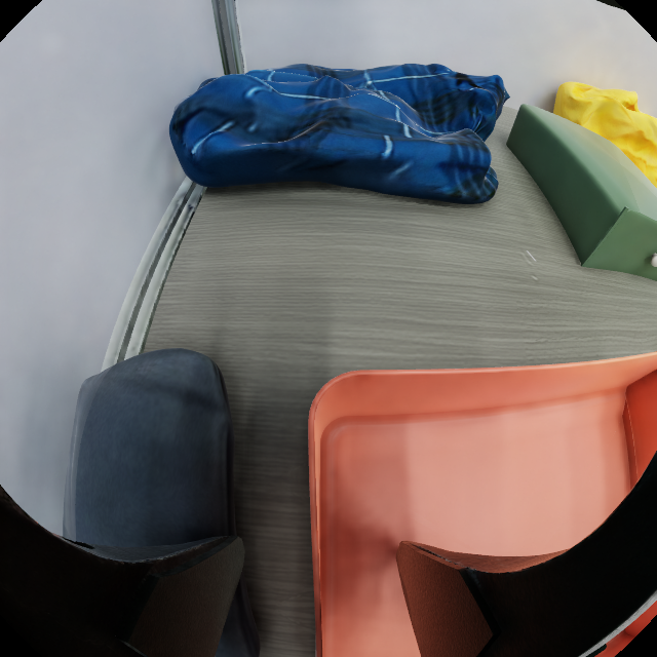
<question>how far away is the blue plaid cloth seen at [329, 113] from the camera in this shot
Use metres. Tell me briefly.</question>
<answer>The blue plaid cloth seen at [329, 113] appears at a camera distance of 0.177 metres.</answer>
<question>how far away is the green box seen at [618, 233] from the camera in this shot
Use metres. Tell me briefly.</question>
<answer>The green box seen at [618, 233] appears at a camera distance of 0.142 metres.</answer>
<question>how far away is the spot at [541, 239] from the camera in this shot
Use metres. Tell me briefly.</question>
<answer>The spot at [541, 239] appears at a camera distance of 0.191 metres.</answer>
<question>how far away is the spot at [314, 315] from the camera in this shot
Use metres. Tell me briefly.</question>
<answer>The spot at [314, 315] appears at a camera distance of 0.158 metres.</answer>
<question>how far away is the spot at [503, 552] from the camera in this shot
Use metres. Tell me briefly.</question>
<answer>The spot at [503, 552] appears at a camera distance of 0.096 metres.</answer>
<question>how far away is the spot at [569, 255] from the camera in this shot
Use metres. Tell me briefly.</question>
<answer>The spot at [569, 255] appears at a camera distance of 0.185 metres.</answer>
